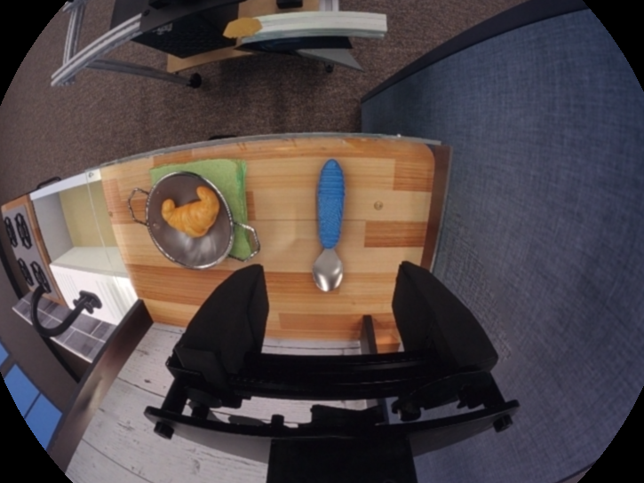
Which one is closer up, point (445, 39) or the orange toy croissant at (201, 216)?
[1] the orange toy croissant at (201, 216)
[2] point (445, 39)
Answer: [1]
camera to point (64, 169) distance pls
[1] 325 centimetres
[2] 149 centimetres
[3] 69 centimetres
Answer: [3]
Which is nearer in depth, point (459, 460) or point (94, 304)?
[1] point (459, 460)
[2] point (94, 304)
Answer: [1]
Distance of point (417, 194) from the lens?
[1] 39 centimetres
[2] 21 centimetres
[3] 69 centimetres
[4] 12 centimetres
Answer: [2]
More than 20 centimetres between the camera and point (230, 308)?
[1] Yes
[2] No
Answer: [2]
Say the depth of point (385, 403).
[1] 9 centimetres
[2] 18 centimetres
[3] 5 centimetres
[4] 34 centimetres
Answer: [2]
